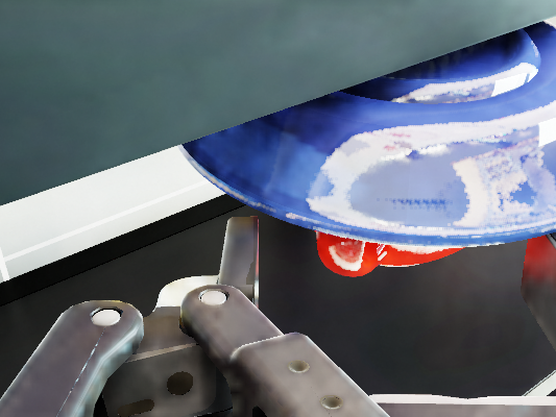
[INFO] proximity winner point <473, 269> vs point <362, 33>: Point <362, 33>
[INFO] point <362, 33> ↔ point <333, 213> distance: 4 cm
[INFO] point <50, 398> to point <168, 337> dist: 3 cm
[INFO] point <470, 273> z-depth: 54 cm
[INFO] Euclidean distance point <470, 273> to point <69, 270>: 31 cm
[INFO] point <168, 337> distance from viewpoint: 12 cm
[INFO] point <50, 398> range from camera: 10 cm
